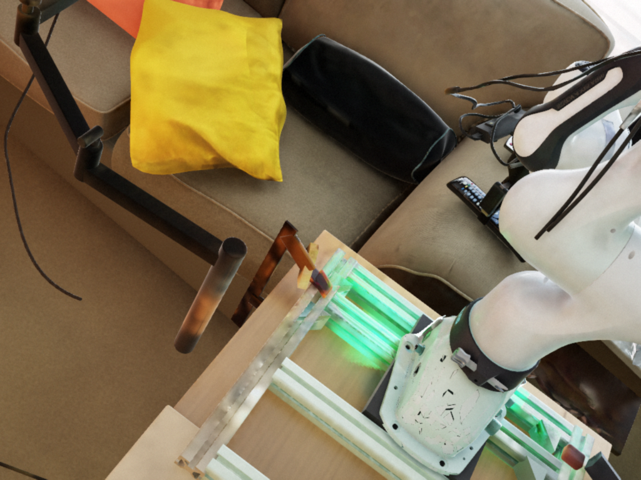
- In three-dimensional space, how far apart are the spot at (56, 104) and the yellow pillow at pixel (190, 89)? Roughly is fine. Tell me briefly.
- I get 0.6 m.
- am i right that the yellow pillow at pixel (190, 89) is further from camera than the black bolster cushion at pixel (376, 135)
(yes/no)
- No
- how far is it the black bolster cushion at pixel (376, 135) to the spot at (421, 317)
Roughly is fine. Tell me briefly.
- roughly 0.7 m
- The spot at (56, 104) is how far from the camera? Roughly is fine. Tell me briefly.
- The depth is 1.0 m.
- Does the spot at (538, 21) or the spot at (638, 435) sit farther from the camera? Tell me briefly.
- The spot at (638, 435) is further.
